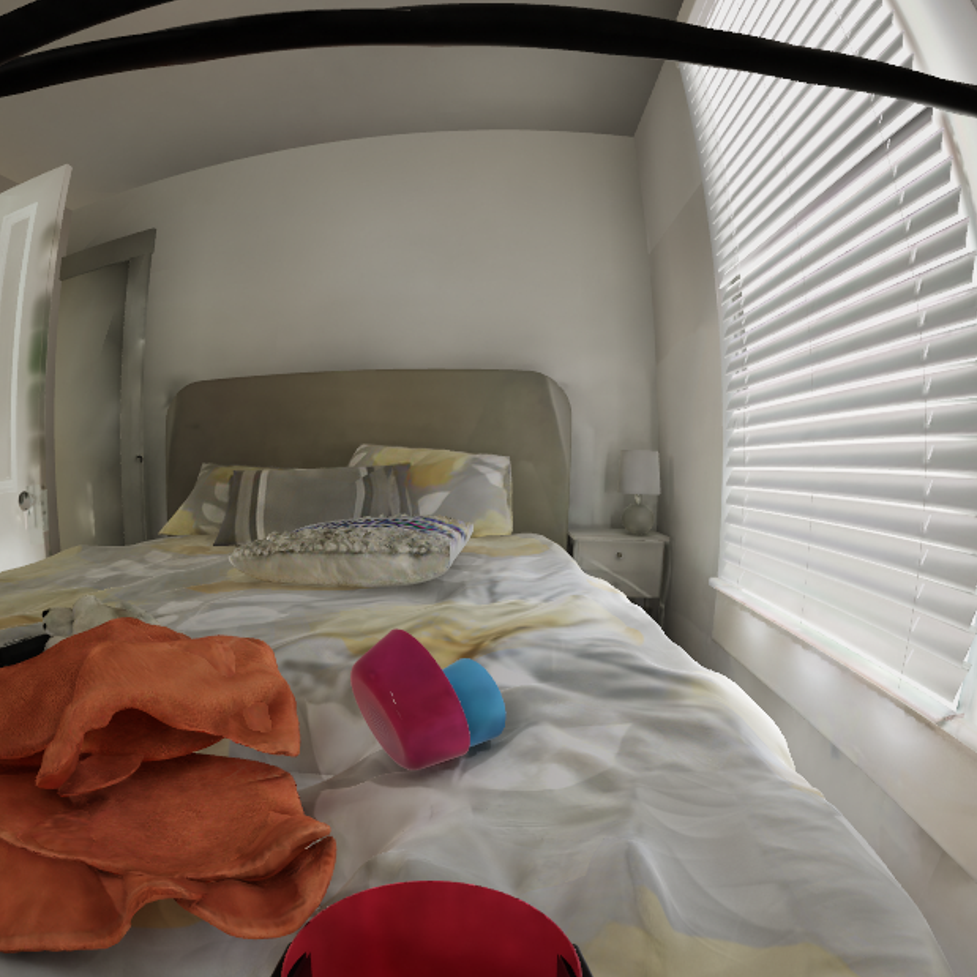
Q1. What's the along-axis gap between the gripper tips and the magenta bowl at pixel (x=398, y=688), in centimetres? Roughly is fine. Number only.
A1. 25

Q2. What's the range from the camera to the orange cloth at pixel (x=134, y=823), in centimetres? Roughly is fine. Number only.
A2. 30

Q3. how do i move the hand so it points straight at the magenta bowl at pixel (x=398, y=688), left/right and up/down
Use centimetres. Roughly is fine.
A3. left by 3 and up by 7

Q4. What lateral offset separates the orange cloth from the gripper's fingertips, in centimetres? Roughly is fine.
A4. left by 20

